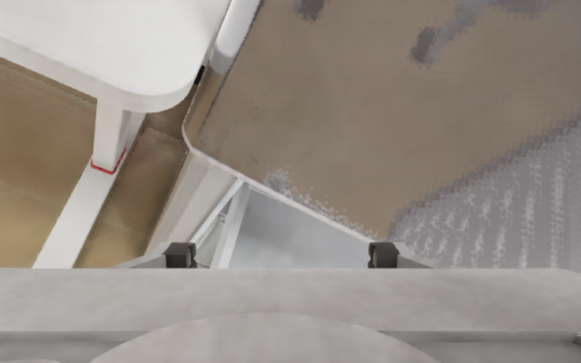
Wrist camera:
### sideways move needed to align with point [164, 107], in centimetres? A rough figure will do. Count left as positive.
+6

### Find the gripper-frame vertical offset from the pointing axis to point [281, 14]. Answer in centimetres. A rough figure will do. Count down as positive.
-10

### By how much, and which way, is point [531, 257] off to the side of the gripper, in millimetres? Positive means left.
-167

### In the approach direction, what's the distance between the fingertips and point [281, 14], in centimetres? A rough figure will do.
2

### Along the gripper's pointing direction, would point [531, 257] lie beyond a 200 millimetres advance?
no

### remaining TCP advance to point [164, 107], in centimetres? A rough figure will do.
4

